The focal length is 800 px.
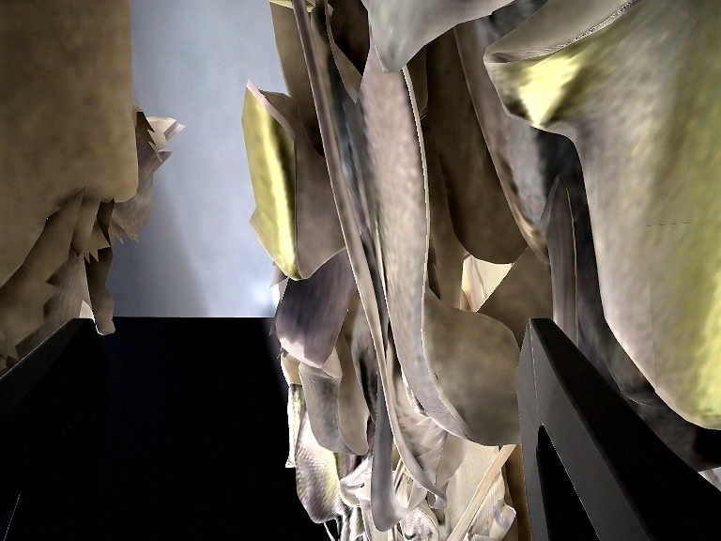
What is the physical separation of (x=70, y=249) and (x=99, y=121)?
0.065m

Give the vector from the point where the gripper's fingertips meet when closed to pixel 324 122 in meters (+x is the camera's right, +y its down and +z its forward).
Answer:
(-0.002, -0.047, 0.079)

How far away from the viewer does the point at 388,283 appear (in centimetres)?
22.3

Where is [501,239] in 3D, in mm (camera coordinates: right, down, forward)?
(46, -10, 258)

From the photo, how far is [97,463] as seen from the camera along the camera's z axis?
4.48 inches

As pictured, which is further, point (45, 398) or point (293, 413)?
point (293, 413)

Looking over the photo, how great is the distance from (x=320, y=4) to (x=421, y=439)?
15.5cm

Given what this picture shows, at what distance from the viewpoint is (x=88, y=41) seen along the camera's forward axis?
0.373 metres

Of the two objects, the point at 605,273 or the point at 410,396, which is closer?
the point at 605,273

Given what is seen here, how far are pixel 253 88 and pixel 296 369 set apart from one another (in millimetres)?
1040

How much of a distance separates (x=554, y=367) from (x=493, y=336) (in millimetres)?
142

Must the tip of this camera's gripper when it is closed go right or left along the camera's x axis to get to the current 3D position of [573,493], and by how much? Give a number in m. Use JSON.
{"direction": "right", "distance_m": 0.035}

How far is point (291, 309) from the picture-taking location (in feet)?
0.877

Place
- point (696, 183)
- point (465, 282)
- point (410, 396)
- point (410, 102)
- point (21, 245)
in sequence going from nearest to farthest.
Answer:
point (696, 183), point (410, 102), point (410, 396), point (21, 245), point (465, 282)

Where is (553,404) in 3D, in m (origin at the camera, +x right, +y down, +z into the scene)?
(0.024, 0.016, 0.098)

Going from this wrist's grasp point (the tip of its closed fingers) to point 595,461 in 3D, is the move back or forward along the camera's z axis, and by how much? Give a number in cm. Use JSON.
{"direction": "back", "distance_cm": 3.4}

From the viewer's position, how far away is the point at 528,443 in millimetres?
112

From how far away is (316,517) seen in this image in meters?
0.988

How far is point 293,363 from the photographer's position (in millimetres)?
1246

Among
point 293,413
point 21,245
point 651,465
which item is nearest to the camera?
point 651,465

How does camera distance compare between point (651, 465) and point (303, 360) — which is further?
point (303, 360)

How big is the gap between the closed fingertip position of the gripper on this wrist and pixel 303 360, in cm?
15.3

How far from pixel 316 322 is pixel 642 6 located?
14.8 cm

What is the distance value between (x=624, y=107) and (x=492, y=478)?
592 mm

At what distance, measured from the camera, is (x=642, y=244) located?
178 millimetres

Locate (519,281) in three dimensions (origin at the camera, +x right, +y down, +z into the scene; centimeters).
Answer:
(5.0, 0.3, 25.3)

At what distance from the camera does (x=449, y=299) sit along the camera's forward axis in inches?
12.29
